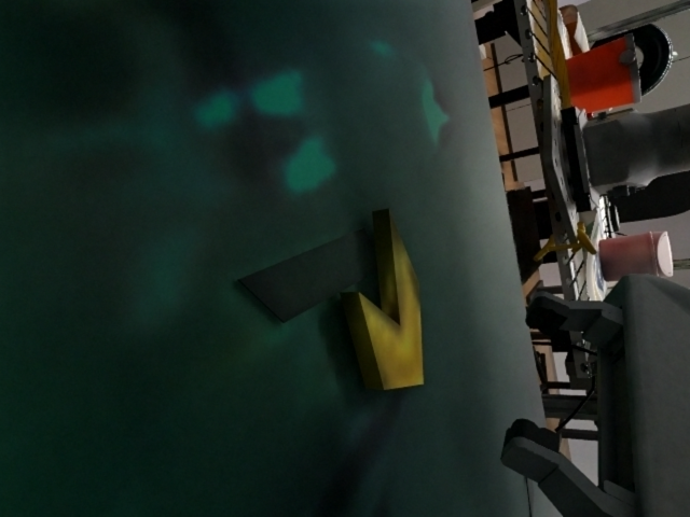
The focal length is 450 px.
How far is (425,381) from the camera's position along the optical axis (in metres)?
0.294

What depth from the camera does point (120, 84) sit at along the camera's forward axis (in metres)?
0.142

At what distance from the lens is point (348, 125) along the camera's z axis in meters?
0.255

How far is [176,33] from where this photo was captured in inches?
6.40

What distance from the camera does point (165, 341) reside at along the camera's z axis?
0.470 feet

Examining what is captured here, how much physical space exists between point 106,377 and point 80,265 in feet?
0.105

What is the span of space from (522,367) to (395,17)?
14.87 inches

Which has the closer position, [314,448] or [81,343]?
[81,343]

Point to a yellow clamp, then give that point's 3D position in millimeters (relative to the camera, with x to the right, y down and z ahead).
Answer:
(581, 240), at (408, -31, 783)

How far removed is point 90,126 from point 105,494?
10.3cm

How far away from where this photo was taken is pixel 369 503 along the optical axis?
0.224 meters

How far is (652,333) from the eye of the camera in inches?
9.30

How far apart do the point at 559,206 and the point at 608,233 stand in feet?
4.211

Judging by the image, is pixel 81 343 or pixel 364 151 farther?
pixel 364 151

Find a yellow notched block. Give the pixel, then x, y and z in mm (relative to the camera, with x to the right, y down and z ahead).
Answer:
(385,331), at (21, 38, 235)

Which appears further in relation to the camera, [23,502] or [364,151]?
[364,151]

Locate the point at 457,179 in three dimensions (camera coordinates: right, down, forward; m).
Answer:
(0.100, -0.070, 0.401)

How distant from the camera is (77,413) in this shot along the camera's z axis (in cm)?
11.9

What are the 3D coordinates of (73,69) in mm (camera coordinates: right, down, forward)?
(-78, -54, 130)
